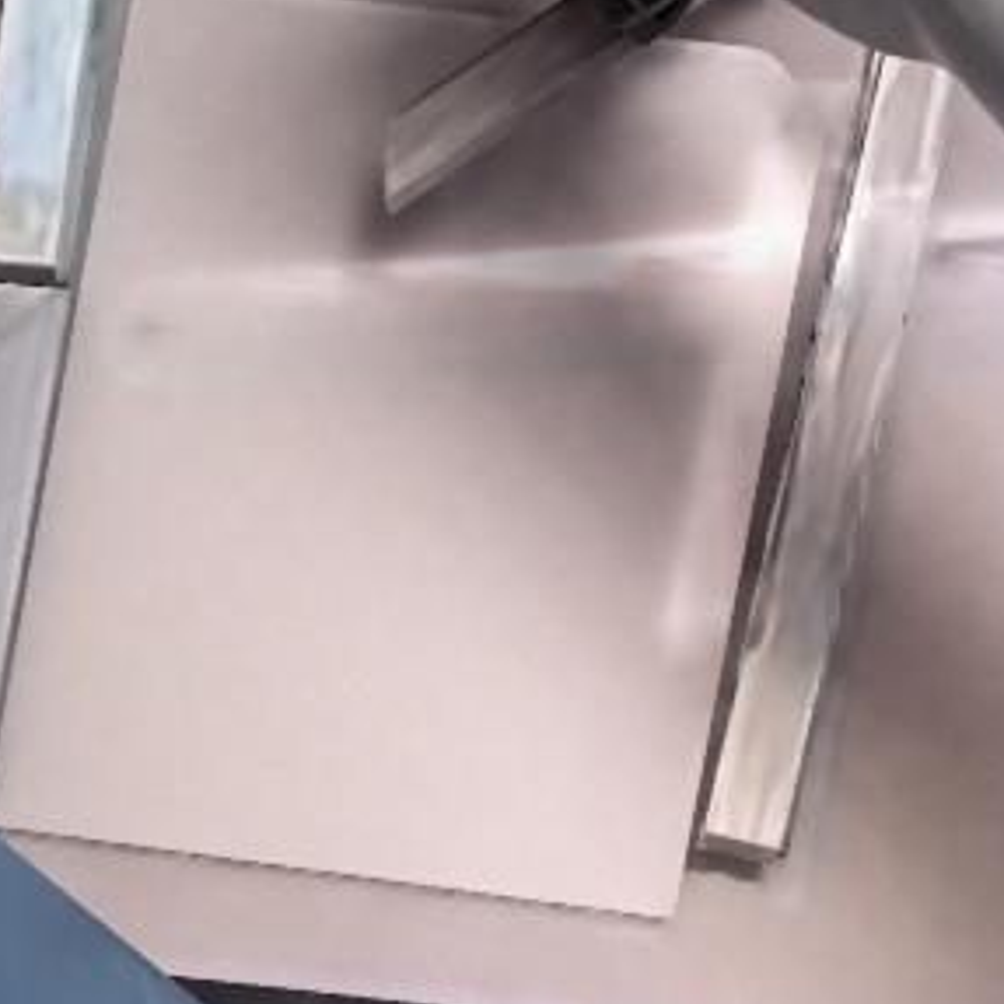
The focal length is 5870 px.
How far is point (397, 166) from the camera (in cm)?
184.6
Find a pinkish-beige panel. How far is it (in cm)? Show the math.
Position in the image: (362, 610)
Endpoints: (63, 381), (751, 505)
Apparent size = √((751 − 63)² + (505 − 381)²) = 699 px
True size ≈ 22.3 cm
Distance = focal length × true size / apparent size = 5870 × 22.3 / 699 = 187.3 cm
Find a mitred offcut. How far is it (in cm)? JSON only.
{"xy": [484, 89], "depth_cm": 185.9}
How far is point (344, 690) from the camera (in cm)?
183.2
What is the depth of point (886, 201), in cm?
188.8
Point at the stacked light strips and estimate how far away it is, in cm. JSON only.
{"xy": [872, 278], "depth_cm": 187.6}
